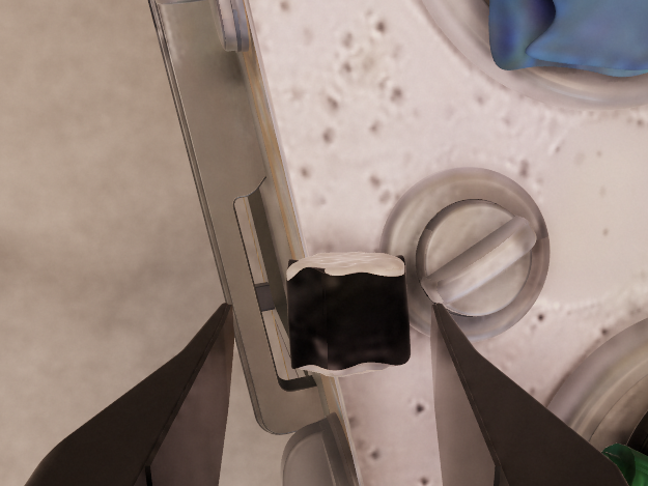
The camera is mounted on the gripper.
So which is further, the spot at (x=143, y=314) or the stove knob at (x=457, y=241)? The spot at (x=143, y=314).
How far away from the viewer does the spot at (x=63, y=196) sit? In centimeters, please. Around 76.8cm.
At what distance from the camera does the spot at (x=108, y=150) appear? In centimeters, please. Around 77.0cm.
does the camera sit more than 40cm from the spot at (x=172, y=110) Yep.
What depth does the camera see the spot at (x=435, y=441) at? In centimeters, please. Around 21.8cm.
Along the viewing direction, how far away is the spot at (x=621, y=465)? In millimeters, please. Around 194mm.
